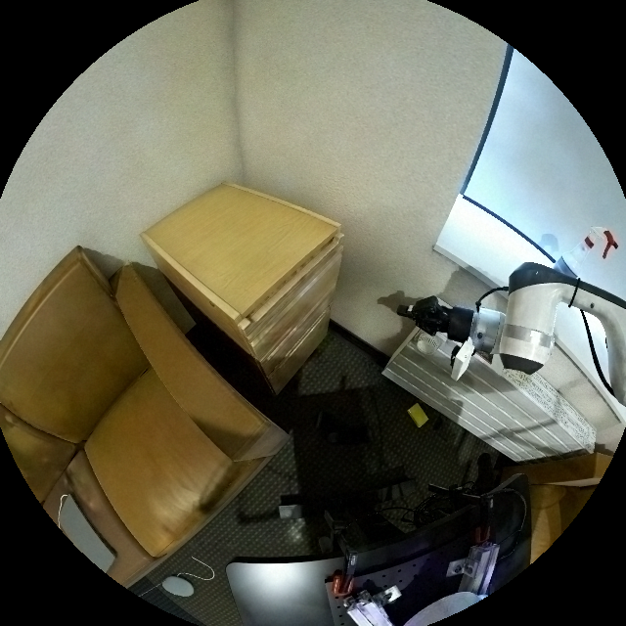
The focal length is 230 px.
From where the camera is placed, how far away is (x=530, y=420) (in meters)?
0.49

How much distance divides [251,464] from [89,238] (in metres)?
0.82

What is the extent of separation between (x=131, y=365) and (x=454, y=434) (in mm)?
1479

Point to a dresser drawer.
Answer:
(273, 335)

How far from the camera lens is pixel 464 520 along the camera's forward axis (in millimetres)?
215

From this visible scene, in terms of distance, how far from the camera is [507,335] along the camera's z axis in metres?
0.27

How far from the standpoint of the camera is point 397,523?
2.293 feet

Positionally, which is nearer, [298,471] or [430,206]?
[430,206]

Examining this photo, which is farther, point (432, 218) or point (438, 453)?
point (438, 453)

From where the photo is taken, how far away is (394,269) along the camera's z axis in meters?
0.69

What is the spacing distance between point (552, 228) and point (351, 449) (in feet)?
4.07

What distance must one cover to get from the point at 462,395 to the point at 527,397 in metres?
0.26

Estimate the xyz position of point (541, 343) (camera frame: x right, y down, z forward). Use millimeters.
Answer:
(339, 46, 218)

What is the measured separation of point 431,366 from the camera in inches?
27.42

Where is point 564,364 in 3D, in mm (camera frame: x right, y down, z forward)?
(813, 166, 402)

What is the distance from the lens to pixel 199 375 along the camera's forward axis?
1.321 ft

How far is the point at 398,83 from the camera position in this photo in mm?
294
